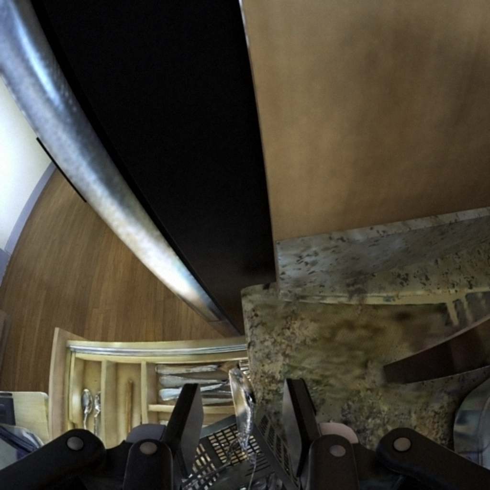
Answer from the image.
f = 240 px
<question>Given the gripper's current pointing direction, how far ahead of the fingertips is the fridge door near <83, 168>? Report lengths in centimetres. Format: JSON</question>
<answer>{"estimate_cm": 8.3}</answer>
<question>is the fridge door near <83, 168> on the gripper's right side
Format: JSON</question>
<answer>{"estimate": false}</answer>
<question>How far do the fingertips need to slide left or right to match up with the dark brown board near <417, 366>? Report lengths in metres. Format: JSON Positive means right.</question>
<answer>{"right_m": 0.161}</answer>
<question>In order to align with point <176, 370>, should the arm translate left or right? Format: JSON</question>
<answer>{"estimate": "left"}</answer>
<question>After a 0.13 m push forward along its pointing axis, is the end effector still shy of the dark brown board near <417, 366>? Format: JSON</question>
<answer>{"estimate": false}</answer>
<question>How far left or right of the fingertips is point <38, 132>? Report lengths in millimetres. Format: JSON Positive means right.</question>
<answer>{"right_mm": -163}</answer>
